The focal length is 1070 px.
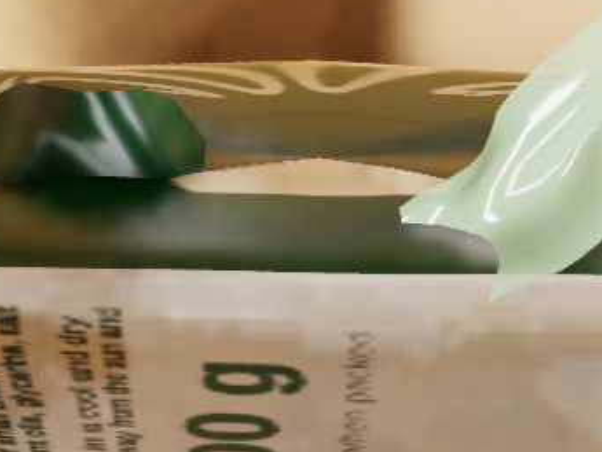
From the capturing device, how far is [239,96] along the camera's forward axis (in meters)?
0.067

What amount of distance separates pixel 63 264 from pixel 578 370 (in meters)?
0.027

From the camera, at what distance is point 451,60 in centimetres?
11.2

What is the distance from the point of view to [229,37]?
0.115 m

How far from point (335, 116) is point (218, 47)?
5.4cm

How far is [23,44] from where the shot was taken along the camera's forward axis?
12.1 centimetres

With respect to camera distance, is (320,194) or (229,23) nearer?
(320,194)

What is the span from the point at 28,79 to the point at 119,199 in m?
0.016

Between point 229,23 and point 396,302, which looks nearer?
point 396,302

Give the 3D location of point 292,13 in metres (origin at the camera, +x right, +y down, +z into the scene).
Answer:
(-0.001, -0.022, 0.112)

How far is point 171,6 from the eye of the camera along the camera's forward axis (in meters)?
0.115

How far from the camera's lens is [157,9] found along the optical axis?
0.115 metres

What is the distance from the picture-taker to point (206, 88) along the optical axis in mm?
68

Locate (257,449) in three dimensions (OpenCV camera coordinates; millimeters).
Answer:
(-2, 12, 59)

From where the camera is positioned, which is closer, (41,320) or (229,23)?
(41,320)

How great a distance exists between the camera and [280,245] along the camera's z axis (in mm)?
54

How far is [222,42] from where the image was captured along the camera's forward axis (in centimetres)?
11.6

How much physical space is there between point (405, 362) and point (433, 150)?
14 millimetres

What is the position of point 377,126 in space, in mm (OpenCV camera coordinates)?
(5, -6, 64)

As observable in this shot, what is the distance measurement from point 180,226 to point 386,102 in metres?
0.018
